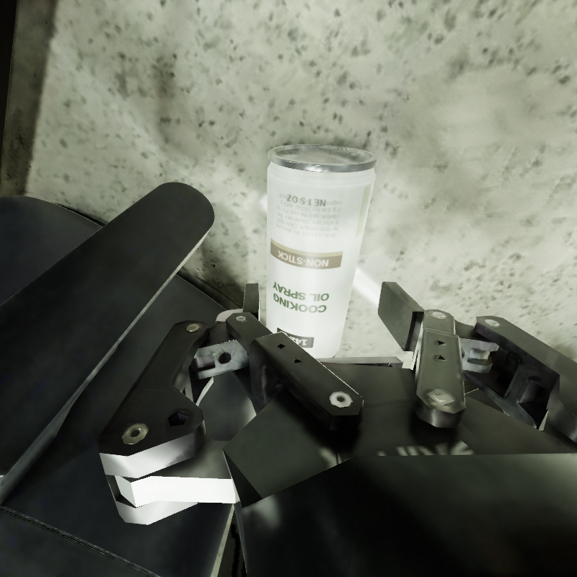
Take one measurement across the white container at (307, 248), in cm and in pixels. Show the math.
Physical size ≈ 4.9 cm
Edge pixels: (266, 243), (358, 256)
Size in pixels = √((358 − 266)² + (256 − 243)²) = 93 px
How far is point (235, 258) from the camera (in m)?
0.21
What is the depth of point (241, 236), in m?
0.20
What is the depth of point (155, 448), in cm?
6.6
